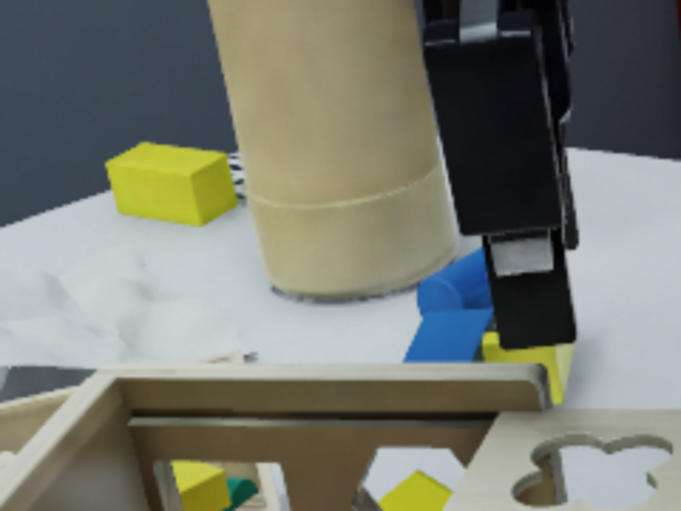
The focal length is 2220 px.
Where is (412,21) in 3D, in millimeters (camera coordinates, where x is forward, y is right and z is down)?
(1011, 33, -105)

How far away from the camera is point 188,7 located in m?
2.280

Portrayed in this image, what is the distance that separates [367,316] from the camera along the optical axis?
3.324 feet

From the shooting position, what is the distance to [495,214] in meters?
0.556

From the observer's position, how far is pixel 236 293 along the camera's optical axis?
106.2 centimetres

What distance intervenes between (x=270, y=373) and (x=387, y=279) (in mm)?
382

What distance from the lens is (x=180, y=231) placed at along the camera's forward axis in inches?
45.14

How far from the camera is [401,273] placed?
102.6 cm

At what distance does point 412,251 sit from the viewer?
1.026 meters

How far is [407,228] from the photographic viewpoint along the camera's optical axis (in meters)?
1.021

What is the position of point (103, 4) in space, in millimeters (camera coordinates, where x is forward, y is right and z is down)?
(2234, -229, -244)
